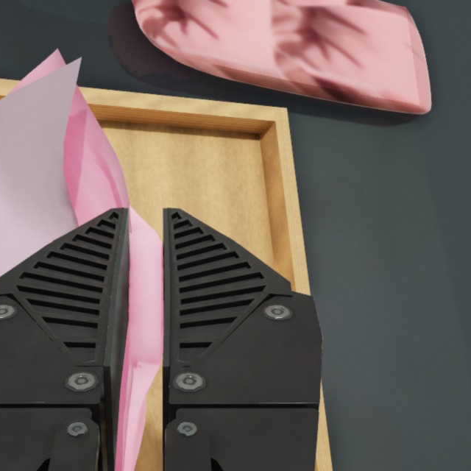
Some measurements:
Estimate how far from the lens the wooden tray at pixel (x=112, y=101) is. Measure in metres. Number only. 0.355
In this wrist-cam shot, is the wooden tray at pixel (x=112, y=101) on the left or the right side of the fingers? left
